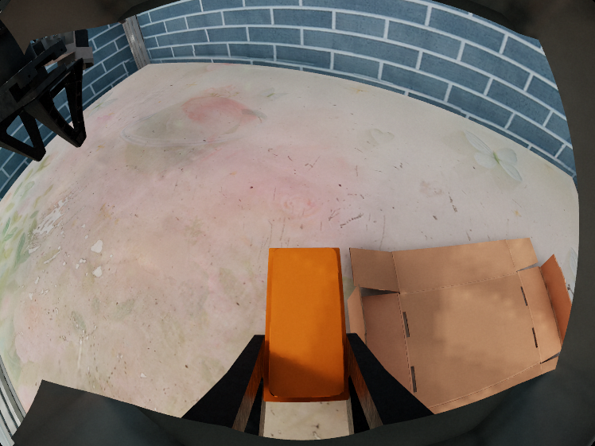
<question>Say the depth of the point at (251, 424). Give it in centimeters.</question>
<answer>7 cm</answer>
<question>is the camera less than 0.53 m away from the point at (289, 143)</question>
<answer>yes</answer>
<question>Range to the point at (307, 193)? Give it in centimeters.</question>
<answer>26 cm</answer>
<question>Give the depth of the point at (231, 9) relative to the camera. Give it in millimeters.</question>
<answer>381 mm</answer>
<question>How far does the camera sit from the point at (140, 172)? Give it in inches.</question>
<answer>12 in</answer>
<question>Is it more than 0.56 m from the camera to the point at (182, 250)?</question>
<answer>no</answer>
